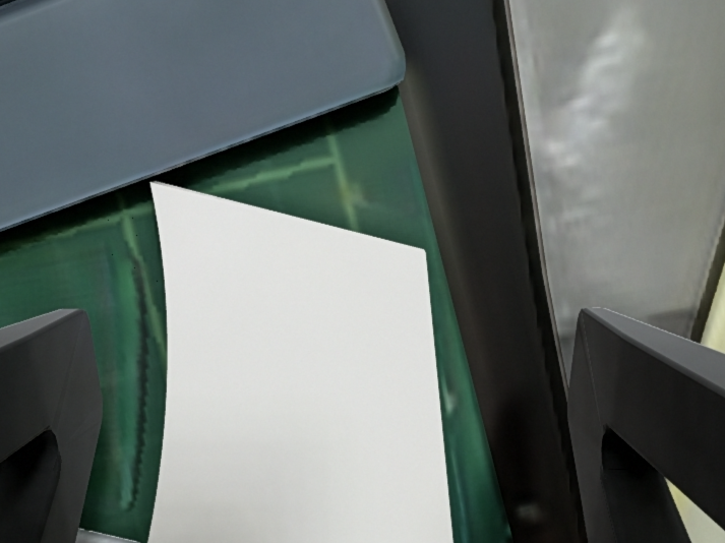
The spot at 548,170 or the spot at 66,515: which one is nearer the camera? Format: JSON
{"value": "spot at 66,515"}
depth from camera for the white offcut at 316,444
I need it in cm. Format: JSON
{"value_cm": 11.9}
depth from camera for the spot at 213,23
I need it in cm. Format: JSON
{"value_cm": 11.0}
